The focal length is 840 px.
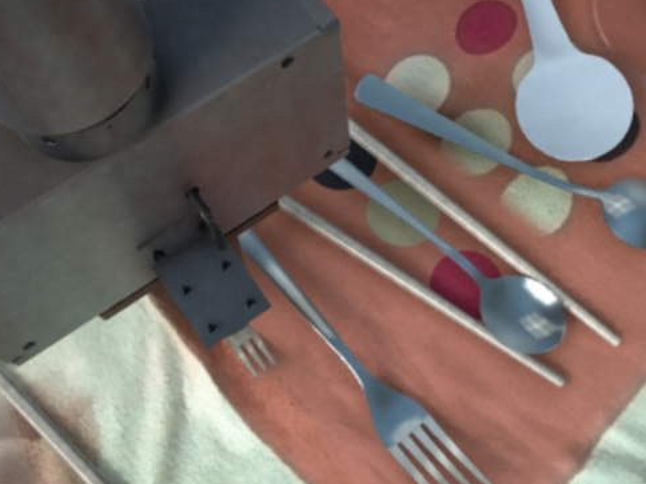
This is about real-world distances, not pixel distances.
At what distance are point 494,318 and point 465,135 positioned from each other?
0.309ft

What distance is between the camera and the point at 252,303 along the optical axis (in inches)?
11.77

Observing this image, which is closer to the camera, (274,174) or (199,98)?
(199,98)

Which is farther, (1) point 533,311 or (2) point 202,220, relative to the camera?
(1) point 533,311

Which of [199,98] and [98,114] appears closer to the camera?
[98,114]

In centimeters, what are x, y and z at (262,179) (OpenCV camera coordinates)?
(-2.1, -2.2, 29.6)

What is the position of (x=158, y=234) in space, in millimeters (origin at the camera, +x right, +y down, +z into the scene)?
(-54, -3, 282)

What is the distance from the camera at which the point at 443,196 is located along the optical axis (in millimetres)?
407

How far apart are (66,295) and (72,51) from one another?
0.112 metres

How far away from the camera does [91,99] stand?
0.674ft

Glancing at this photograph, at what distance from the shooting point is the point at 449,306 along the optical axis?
38.7cm

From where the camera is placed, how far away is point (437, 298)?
1.275 feet

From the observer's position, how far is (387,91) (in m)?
0.421

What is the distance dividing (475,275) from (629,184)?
90 millimetres

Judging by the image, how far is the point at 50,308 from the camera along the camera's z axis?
0.280 meters

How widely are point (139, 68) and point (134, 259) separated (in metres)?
0.090

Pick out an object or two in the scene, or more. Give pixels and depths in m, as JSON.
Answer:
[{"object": "small steel fork", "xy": [239, 335], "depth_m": 0.393}, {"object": "steel spoon", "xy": [633, 206], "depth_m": 0.393}, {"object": "white spoon", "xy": [557, 94], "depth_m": 0.428}]

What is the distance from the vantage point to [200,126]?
0.247 meters
